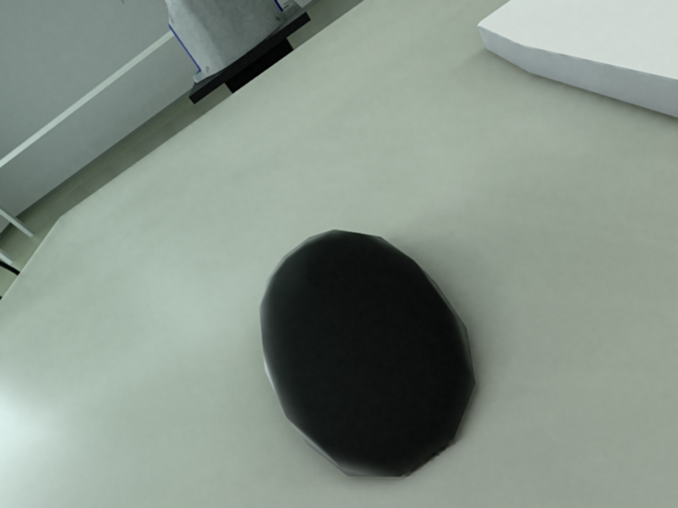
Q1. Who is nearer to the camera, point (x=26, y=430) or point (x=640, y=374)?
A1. Point (x=640, y=374)

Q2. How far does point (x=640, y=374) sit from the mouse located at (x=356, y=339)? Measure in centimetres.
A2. 6.1 cm

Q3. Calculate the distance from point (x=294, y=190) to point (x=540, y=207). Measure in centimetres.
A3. 14.3 cm

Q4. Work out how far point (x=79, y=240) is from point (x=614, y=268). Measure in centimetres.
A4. 46.1 cm

